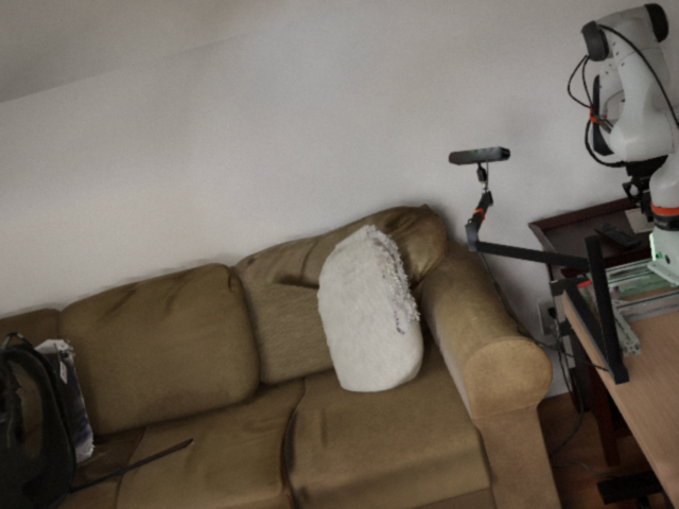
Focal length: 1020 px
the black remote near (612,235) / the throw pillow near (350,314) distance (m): 0.80
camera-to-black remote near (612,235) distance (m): 2.97
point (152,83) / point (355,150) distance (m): 0.67
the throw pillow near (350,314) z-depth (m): 2.90
